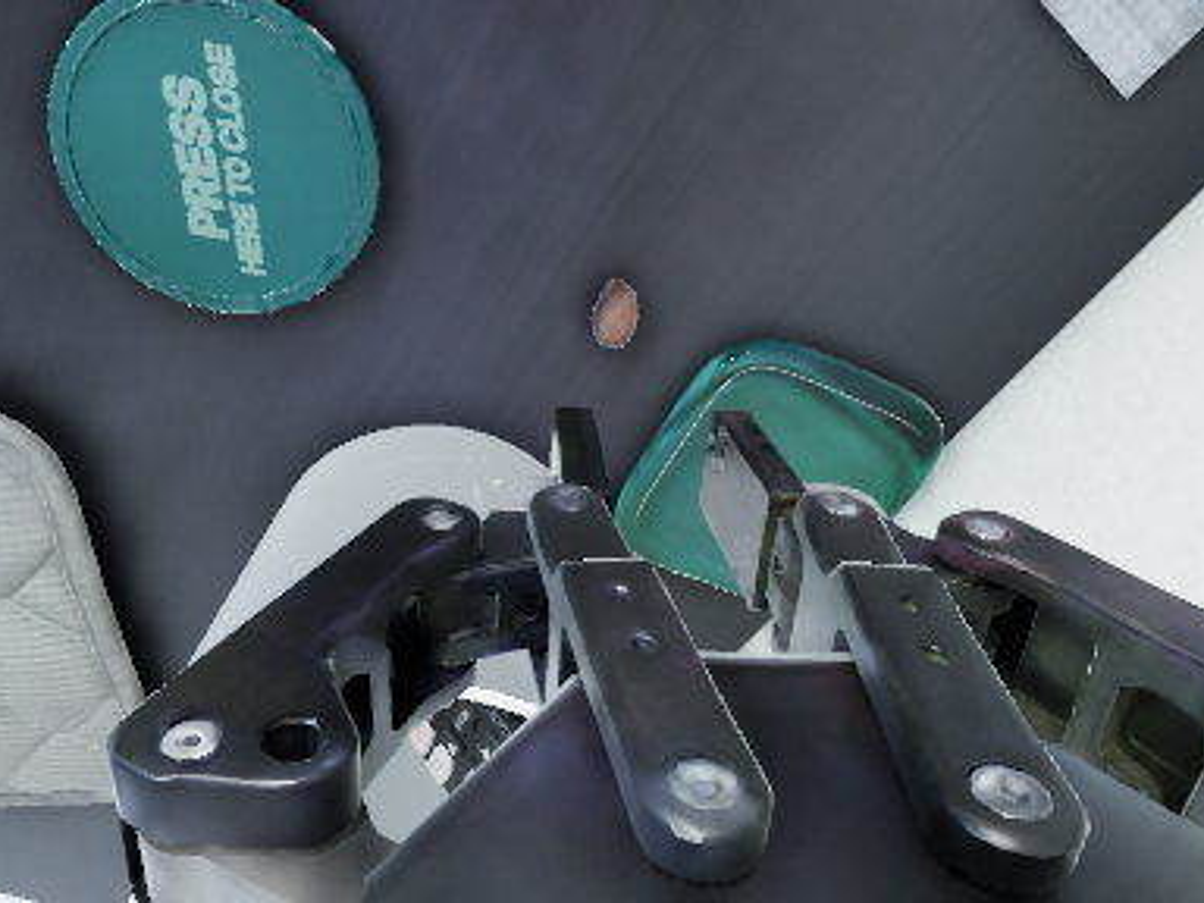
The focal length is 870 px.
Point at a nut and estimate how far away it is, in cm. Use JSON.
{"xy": [616, 308], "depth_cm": 25.1}
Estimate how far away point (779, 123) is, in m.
0.229
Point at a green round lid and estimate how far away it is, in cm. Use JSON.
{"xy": [214, 208], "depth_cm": 23.9}
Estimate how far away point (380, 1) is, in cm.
21.5
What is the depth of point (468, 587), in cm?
12.0
